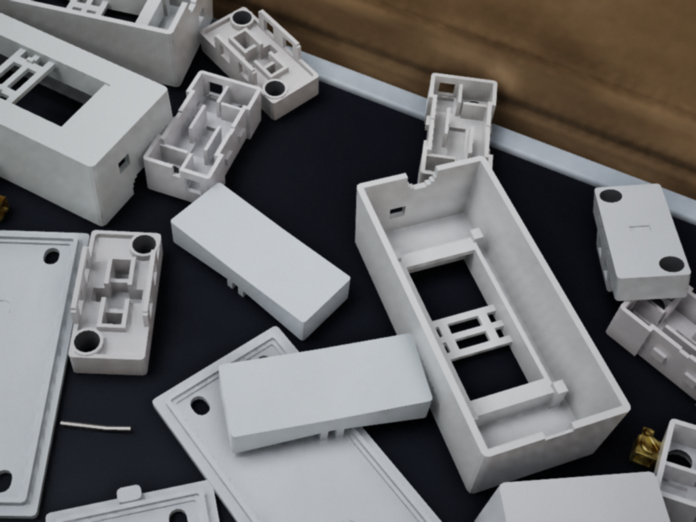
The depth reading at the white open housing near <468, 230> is 25.3 centimetres.
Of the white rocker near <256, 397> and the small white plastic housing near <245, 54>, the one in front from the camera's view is the white rocker.
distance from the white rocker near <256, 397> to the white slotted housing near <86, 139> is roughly 8.2 centimetres
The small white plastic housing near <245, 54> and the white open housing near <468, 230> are 8.7 centimetres apart.
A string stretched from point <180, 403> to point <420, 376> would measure 5.7 centimetres.
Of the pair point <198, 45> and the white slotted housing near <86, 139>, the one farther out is point <198, 45>.
